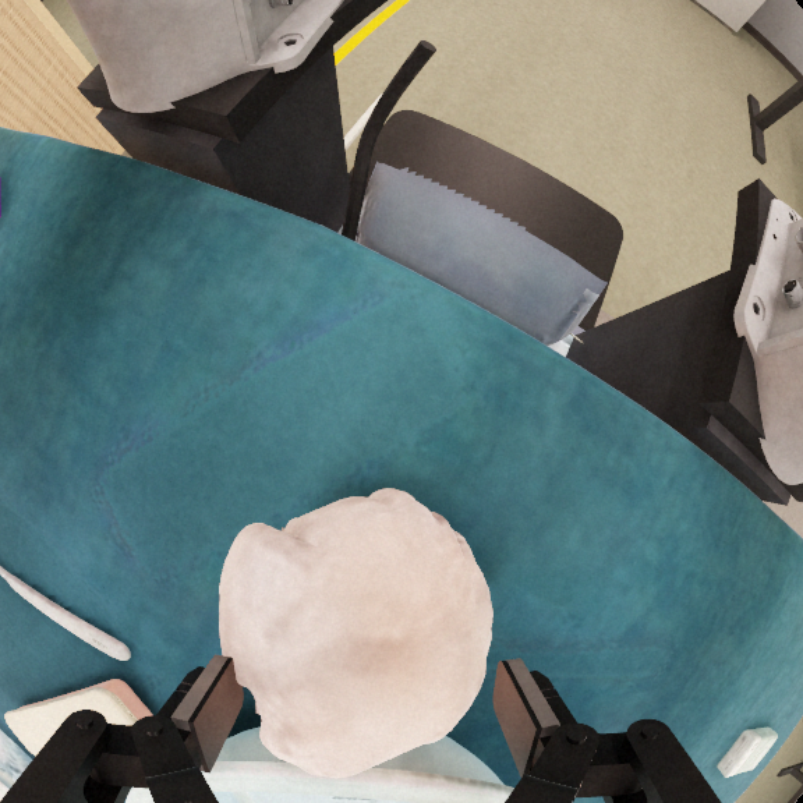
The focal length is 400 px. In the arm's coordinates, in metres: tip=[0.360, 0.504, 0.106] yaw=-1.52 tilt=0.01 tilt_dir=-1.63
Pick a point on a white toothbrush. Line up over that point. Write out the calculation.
White toothbrush: at (29, 594)
Where the gripper would land: (368, 638)
Offset right in the picture ≈ -0.239 m
Offset up in the picture ≈ -0.041 m (measured in the arm's xy plane; from this camera angle, the point appears above the landing spot)
Picture right, in the arm's axes = (cos(yaw), sin(yaw)) = (cos(-1.52), sin(-1.52)) = (0.051, -0.999)
Picture up, in the arm's axes = (-sin(yaw), cos(yaw)) = (0.999, 0.051)
Move = offset right * picture right + offset up * picture up = -0.239 * (0.051, -0.999) + (-0.041) * (0.999, 0.051) = (-0.053, 0.237) m
Target = tip + move = (0.360, 0.504) + (-0.053, 0.237) = (0.307, 0.741) m
Length of the move = sqrt((-0.053)^2 + 0.237^2) = 0.243 m
Lined up to begin with (within 0.02 m)? 0.243 >= 0.02, so no
